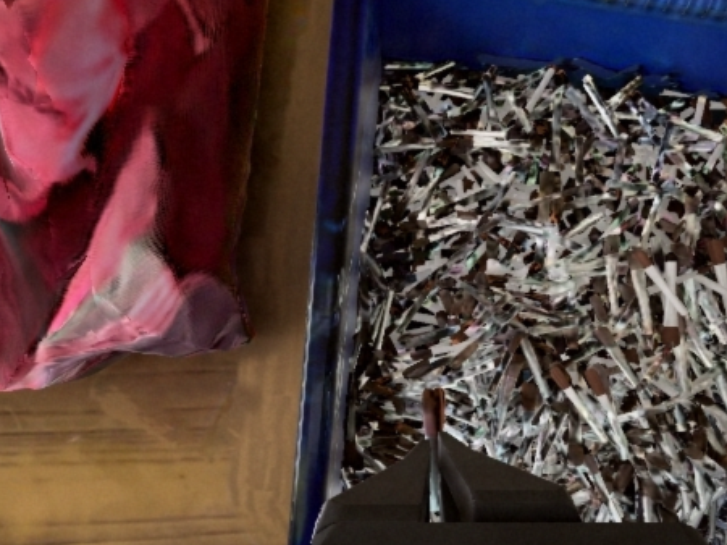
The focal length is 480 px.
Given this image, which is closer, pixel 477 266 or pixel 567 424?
pixel 567 424

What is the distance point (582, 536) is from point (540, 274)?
0.130m

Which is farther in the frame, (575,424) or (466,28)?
(466,28)

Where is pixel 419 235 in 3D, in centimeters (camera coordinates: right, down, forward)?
(2.8, -1.7, 22.9)

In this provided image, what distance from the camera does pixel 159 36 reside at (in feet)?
0.665

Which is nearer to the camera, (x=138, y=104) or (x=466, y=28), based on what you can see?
(x=138, y=104)

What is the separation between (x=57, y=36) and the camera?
170 mm

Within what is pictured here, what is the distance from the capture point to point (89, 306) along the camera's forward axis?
0.581 ft

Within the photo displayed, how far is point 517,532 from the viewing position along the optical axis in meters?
0.079

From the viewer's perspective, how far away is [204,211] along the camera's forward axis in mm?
207

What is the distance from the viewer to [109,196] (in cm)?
18.7

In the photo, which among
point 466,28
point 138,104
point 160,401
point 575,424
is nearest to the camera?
point 575,424

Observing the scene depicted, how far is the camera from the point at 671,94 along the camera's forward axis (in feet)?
0.790

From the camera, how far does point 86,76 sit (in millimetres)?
181

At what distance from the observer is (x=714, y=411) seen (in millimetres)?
190

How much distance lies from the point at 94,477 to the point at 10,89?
0.576 feet

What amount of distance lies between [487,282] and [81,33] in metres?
0.166

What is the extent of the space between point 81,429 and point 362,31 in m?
0.224

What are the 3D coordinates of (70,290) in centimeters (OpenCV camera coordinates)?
(-9.8, 0.7, 17.6)

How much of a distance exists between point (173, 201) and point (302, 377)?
0.086m

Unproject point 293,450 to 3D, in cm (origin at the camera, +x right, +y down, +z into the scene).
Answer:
(-3.5, 9.2, 24.5)

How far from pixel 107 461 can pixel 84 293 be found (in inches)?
4.57

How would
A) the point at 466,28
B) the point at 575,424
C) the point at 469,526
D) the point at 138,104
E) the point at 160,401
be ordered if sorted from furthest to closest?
the point at 160,401
the point at 466,28
the point at 138,104
the point at 575,424
the point at 469,526
